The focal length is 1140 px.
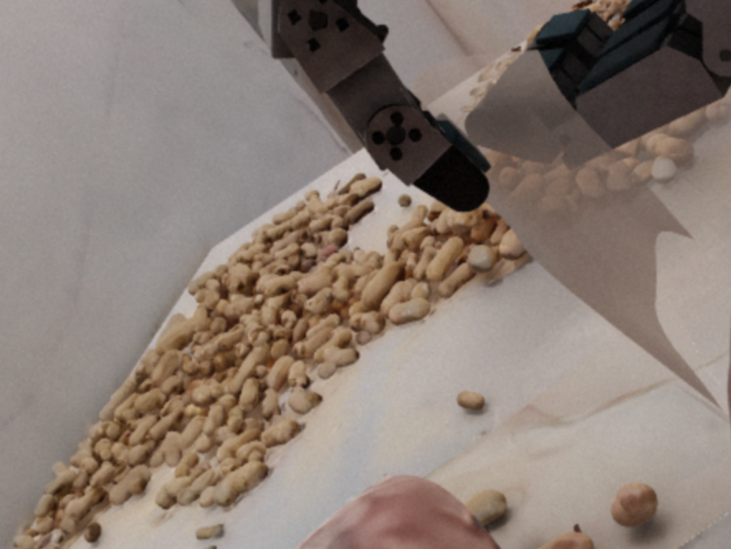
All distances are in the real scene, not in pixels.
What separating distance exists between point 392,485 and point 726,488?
27.3 cm

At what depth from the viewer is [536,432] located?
59.4 centimetres

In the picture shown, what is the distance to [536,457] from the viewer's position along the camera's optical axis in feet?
1.884

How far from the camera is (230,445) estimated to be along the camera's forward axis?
83.1 centimetres

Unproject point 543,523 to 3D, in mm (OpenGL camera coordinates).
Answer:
(82, -116, -526)

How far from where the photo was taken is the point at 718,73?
341 mm

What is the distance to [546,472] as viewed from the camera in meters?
0.558

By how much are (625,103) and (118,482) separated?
0.693 metres

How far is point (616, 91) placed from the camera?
1.179ft

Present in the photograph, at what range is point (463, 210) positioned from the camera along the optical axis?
377 millimetres

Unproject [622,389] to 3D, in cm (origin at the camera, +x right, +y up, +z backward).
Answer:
(12.9, -5.9, -57.8)

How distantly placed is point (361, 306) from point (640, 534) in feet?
1.433

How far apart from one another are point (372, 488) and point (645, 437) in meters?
0.317

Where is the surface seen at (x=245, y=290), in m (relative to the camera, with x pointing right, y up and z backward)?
(-0.113, -0.016, -1.070)

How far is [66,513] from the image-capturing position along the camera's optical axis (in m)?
0.937

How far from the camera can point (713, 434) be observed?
1.656ft

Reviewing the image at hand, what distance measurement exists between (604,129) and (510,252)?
1.348ft
